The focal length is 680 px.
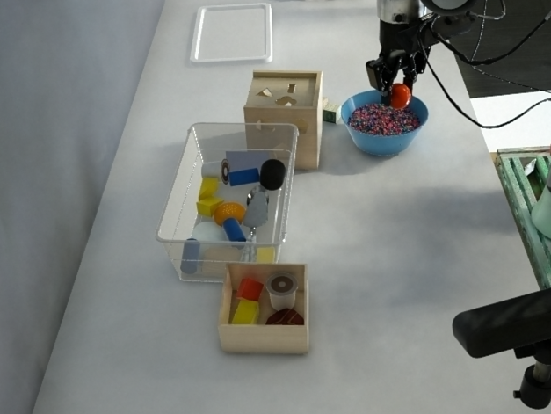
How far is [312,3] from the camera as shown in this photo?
6.409 ft

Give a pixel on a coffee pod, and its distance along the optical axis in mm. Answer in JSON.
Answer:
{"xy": [285, 289], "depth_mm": 1058}

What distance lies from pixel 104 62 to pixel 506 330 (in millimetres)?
1032

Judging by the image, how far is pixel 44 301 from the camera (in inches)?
40.08

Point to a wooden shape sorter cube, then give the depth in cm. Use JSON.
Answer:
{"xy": [265, 105], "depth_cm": 131.3}

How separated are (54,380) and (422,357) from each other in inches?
21.57

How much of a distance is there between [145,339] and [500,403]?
20.85 inches

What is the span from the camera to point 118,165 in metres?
1.41

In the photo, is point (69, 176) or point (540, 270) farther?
point (540, 270)

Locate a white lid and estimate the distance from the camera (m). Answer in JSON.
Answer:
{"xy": [235, 39], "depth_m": 1.801}

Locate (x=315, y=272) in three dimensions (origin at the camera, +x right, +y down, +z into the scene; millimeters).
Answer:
(67, 111, 1150)

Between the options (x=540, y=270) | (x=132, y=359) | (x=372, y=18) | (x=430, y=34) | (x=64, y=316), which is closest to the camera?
(x=132, y=359)

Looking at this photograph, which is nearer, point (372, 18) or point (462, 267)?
point (462, 267)

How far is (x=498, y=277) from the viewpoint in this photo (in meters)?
1.13

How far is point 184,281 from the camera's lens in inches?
45.14

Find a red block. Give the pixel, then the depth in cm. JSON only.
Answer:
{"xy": [248, 285], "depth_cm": 106.9}

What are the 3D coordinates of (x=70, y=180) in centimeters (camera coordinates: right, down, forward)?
(-34.8, -4.5, 114.9)

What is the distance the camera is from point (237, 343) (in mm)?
1013

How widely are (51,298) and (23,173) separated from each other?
212 millimetres

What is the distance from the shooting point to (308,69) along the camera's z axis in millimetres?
1668

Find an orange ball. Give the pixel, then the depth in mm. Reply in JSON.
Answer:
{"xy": [398, 95], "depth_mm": 1322}

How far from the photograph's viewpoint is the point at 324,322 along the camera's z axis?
1.07 metres
